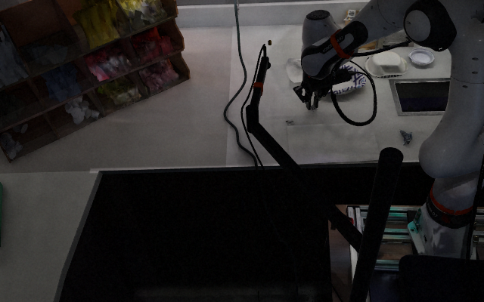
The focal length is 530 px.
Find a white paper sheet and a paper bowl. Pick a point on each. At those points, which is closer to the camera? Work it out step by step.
White paper sheet: at (320, 140), depth: about 169.9 cm
Paper bowl: at (387, 61), depth: about 189.6 cm
Compare the depths: 169.9 < 189.6
Closer to the camera: white paper sheet
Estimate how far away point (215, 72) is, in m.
1.958
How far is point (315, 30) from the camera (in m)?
1.519
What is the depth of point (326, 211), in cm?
115.0
